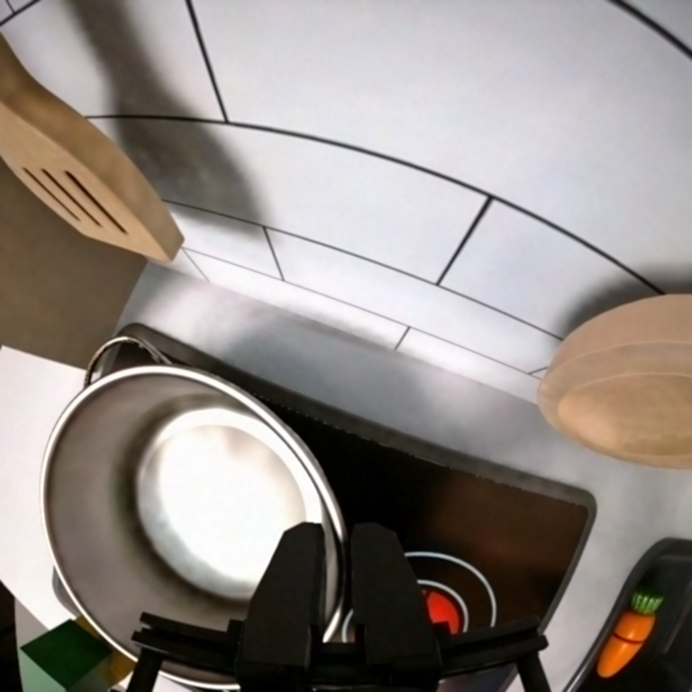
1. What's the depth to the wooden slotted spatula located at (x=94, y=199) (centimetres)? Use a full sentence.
From the lens, the wooden slotted spatula located at (x=94, y=199) is about 5.0 centimetres away.
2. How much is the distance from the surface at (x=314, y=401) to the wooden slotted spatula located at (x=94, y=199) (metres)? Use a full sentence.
The straight-line distance between the surface at (x=314, y=401) and the wooden slotted spatula located at (x=94, y=199) is 0.117 metres.
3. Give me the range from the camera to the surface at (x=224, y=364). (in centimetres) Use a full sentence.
Relative to the camera, the surface at (x=224, y=364) sits at a depth of 15.2 centimetres.
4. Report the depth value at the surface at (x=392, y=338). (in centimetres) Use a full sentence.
The surface at (x=392, y=338) appears at a camera distance of 14.1 centimetres.
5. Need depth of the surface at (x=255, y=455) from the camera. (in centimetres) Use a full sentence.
Relative to the camera, the surface at (x=255, y=455) sits at a depth of 13.9 centimetres.
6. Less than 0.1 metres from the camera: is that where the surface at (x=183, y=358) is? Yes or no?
no
